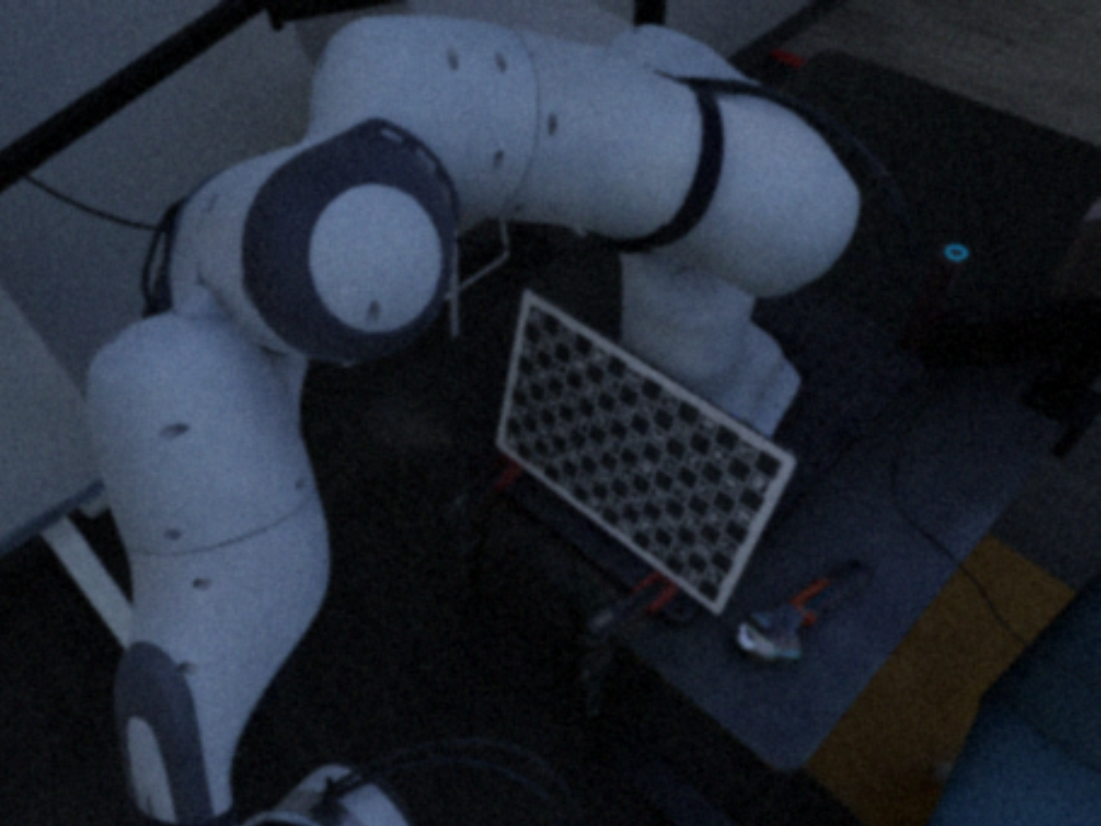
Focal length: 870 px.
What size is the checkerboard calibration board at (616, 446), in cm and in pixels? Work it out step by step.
Actual size: about 29.5 cm
Edges: (508, 378), (759, 535)
Size in pixels = sqrt((759 - 508)^2 + (535 - 378)^2) = 296 px
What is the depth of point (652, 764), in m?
1.435
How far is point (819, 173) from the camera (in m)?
0.548
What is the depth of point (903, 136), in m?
1.229
